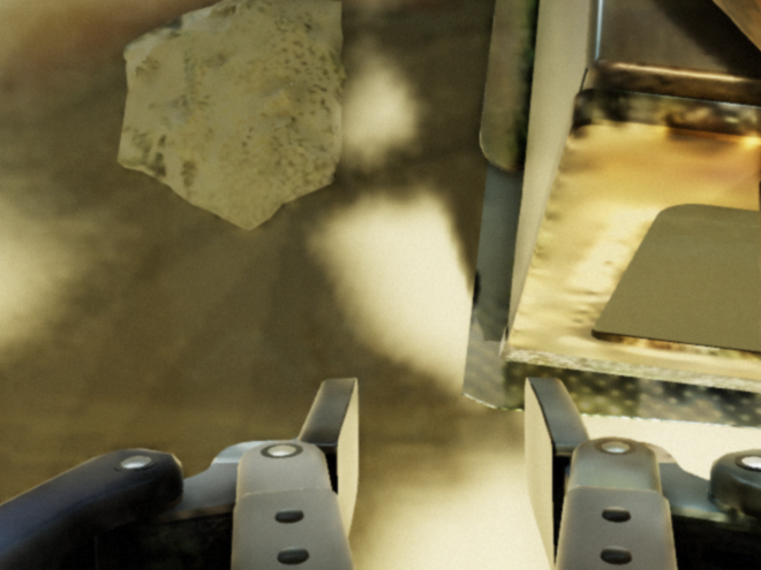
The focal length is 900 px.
Input: how far sideways is the point at <106, 412> from the tool tip
I need it in centimetres.
Output: left by 15.3
Input: What is the two-direction offset between the gripper axis and the beige hexagonal slab @ <277, 67>? I need it in centimetres.
Output: left by 8.6; up by 8.4
Input: Looking at the image, how far left or right of the fingertips is the point at <328, 324>? I need it in centimetres.
Output: left by 5.3
